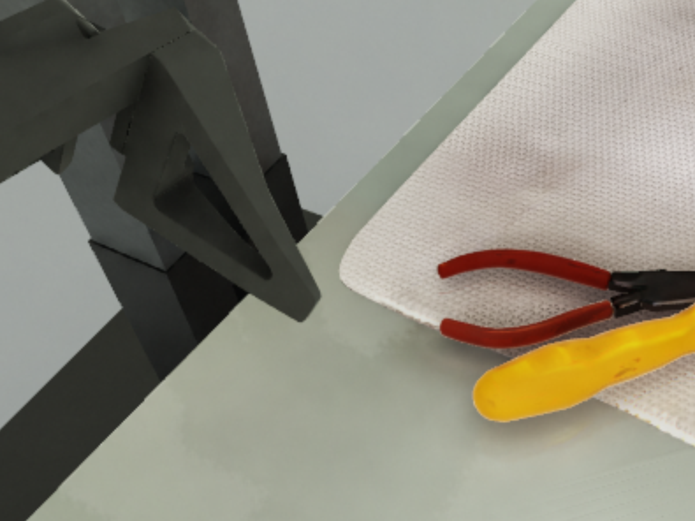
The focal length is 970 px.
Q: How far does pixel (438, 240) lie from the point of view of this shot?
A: That's 17.9 inches.
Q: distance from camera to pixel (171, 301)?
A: Somewhere near 29.0 inches.
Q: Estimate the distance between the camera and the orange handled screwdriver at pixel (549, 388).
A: Close to 14.2 inches.
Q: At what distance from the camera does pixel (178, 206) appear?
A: I'd estimate 11.8 inches.
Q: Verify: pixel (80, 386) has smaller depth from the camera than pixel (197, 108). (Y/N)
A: N
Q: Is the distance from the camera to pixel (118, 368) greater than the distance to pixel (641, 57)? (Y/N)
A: Y
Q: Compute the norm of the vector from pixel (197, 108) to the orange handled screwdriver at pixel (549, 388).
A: They're about 6.9 inches apart.
